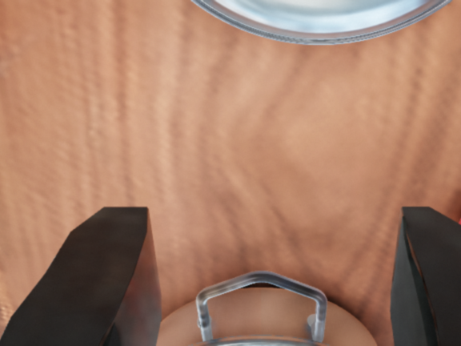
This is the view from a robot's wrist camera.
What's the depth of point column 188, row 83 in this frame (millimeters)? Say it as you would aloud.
one hundred seventy-five millimetres
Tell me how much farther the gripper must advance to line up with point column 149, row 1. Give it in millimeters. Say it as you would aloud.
sixty-one millimetres
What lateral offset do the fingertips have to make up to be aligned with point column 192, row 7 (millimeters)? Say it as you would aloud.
left by twenty millimetres
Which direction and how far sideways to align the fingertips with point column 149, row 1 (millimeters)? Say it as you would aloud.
left by thirty-one millimetres
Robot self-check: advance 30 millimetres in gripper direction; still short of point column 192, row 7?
yes
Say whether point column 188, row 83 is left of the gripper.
yes
